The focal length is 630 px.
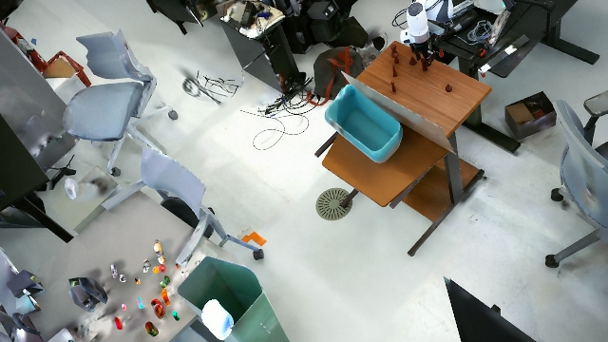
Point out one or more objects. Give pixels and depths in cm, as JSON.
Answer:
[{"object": "teal tub", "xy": [348, 105], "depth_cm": 321.2}, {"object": "office chair", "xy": [580, 163], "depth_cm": 244.7}, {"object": "green bin", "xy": [229, 292], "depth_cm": 294.9}, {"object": "light grey chair", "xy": [129, 103], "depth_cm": 395.9}]

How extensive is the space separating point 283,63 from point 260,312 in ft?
6.537

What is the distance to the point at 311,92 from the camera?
13.655 feet

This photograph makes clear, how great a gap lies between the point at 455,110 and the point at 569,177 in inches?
22.62

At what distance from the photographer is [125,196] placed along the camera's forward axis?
10.856 feet

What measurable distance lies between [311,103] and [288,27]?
1.718ft

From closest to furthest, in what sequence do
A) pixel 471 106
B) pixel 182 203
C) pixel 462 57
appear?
pixel 471 106, pixel 462 57, pixel 182 203

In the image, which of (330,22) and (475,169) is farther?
(330,22)

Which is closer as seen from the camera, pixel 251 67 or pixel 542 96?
pixel 542 96

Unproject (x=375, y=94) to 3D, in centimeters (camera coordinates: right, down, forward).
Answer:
(33.6, -35.8, 293.7)

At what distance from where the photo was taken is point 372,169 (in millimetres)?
3016

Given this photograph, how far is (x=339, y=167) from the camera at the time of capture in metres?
3.074

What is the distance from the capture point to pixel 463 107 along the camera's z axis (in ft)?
9.510

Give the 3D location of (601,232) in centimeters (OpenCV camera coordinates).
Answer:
(125.9, 25.9, 264.8)

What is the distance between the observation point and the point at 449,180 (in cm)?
322.2

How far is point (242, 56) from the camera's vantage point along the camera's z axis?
429.0 centimetres

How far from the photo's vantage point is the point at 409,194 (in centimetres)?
353.4

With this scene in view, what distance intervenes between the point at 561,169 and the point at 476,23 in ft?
2.839
